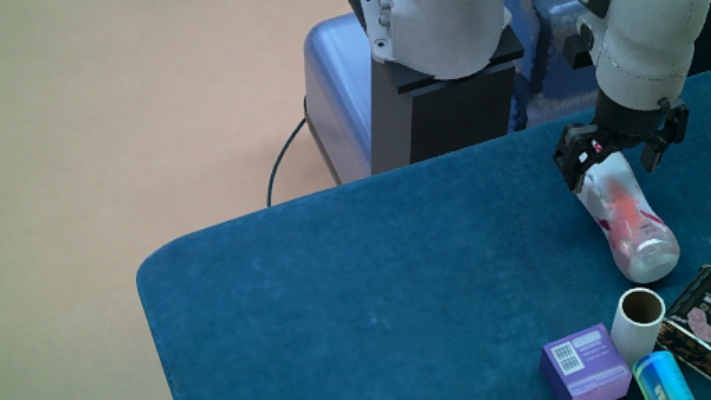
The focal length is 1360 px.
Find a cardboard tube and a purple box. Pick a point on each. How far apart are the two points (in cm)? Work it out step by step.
Cardboard tube: at (638, 304), depth: about 141.3 cm
Purple box: at (567, 364), depth: about 140.1 cm
Difference across the image: about 9.7 cm
Depth difference = 141.3 - 140.1 = 1.2 cm
Straight-line distance = sqrt(difference across the image^2 + depth difference^2) = sqrt(9.7^2 + 1.2^2) = 9.8 cm
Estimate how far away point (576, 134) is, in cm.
141.5
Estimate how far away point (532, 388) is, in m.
1.435
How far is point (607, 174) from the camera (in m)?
1.523
